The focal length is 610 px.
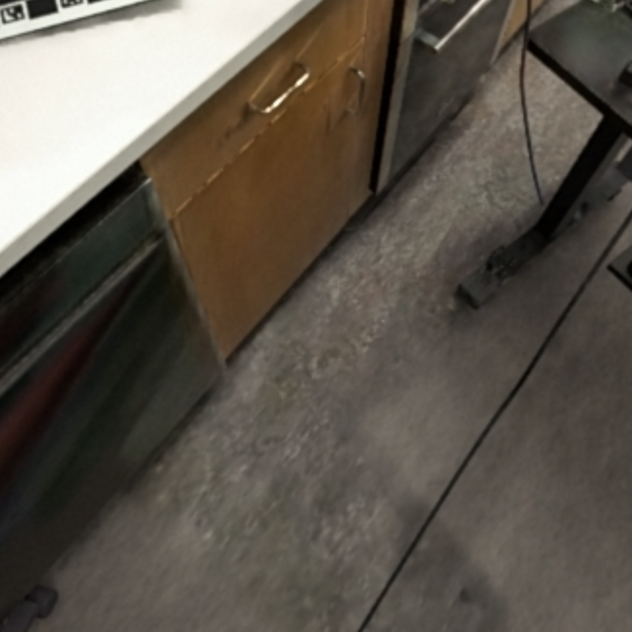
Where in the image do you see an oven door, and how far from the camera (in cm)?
[423, 103], 136.2 cm

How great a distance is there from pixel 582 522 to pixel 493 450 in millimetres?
239

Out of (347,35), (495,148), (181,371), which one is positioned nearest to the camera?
(347,35)

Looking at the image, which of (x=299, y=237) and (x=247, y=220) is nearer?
(x=247, y=220)

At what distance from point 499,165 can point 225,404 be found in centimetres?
100.2

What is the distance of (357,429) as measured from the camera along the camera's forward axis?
1.42 meters

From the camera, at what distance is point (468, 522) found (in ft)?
4.39

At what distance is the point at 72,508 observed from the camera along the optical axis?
112.1 cm

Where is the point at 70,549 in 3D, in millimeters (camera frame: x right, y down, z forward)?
(-492, 469, 1328)

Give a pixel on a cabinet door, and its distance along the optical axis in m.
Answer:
(239, 212), 0.995 m

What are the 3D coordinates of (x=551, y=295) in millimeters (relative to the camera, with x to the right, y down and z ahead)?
(614, -56, 1547)

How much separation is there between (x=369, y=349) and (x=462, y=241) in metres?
0.40

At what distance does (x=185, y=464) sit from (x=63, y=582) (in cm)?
31.1

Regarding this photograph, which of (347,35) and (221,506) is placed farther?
(221,506)

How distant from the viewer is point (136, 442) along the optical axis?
1.18 meters

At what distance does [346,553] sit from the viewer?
1.32 m

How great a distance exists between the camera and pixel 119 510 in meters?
1.35

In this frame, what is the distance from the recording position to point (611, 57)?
0.82 m

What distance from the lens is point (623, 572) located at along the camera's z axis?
1.30m
